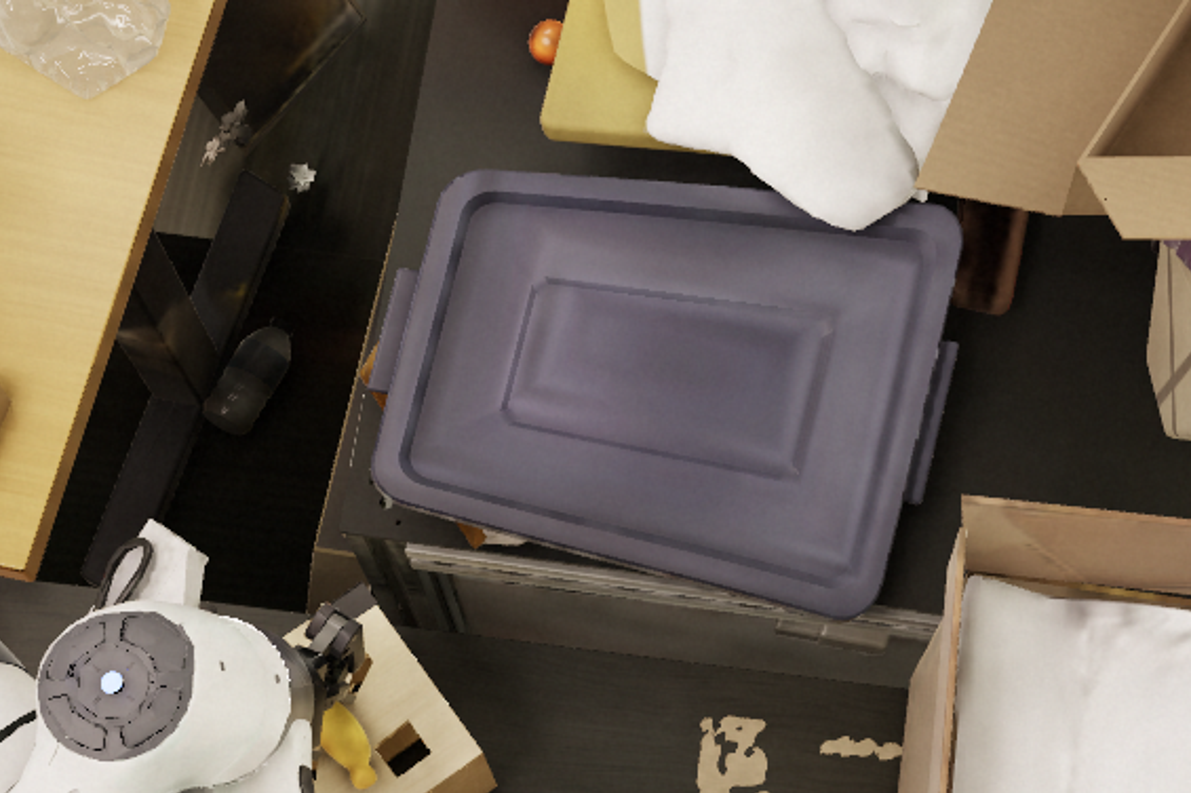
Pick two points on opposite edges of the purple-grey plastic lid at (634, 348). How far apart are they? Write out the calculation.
True size ≈ 38.9 cm
Endpoints: (394, 286), (939, 428)
Apparent size = √((939 − 394)² + (428 − 286)²) = 563 px
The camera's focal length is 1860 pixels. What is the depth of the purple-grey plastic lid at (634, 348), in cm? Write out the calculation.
Distance from the camera = focal length × true size ÷ apparent size = 1860 × 38.9 ÷ 563 = 128.5 cm
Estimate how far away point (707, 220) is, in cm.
128.4
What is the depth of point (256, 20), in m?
2.287
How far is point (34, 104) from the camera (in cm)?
144.4
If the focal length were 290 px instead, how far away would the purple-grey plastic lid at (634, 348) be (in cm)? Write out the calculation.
Distance from the camera = focal length × true size ÷ apparent size = 290 × 38.9 ÷ 563 = 20.0 cm
